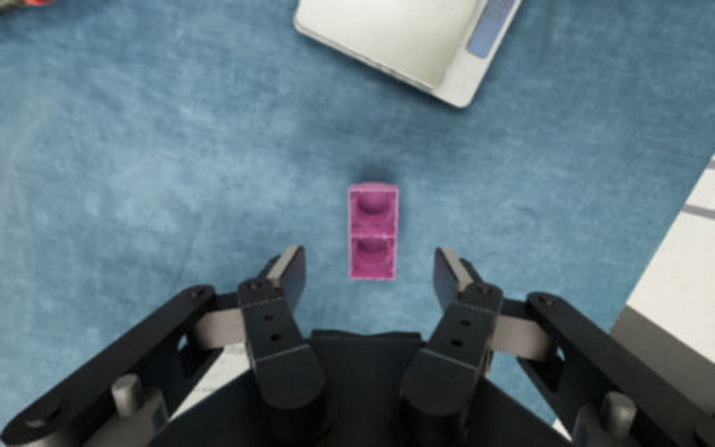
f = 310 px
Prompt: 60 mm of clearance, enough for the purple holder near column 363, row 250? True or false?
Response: True.

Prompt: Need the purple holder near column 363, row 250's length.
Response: around 65 mm

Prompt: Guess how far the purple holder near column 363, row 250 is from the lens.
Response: It's about 245 mm away.

